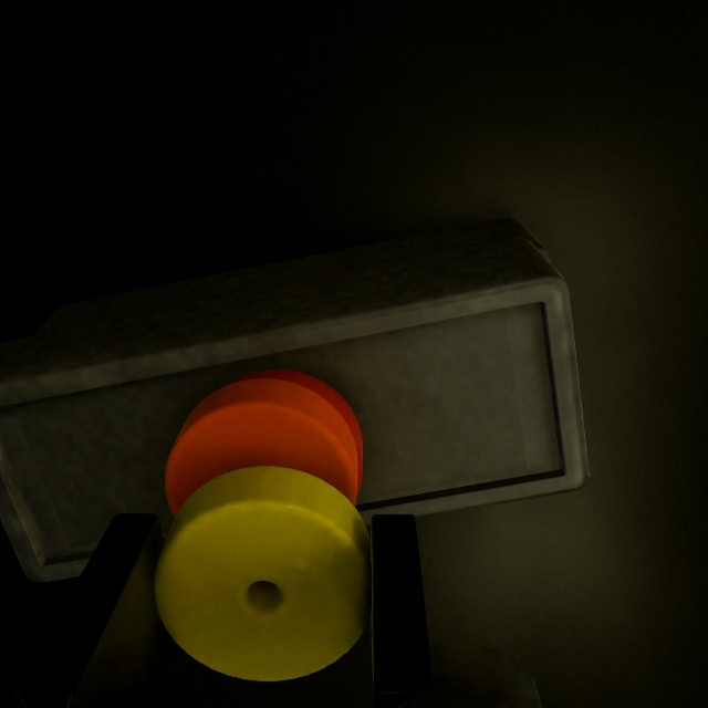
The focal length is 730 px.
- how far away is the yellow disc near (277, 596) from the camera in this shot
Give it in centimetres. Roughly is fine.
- ~12 cm
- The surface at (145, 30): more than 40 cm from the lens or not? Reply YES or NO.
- NO
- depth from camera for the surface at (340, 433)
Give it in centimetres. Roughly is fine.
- ~13 cm
